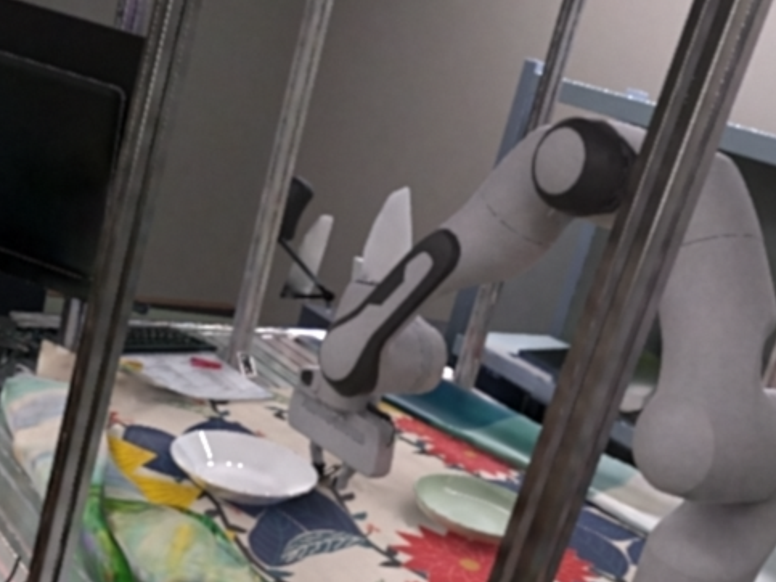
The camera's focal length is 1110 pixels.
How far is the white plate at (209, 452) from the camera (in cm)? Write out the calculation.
Real span ≈ 19.8 cm
Edges: (170, 450), (314, 486)
Span in the image = √((314 - 170)² + (486 - 450)²) = 148 px
Distance = focal length · real span / span in the image = 1110 · 19.8 / 148 = 148.5 cm
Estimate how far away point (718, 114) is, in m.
0.609
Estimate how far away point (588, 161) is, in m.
1.116
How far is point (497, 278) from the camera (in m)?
1.329
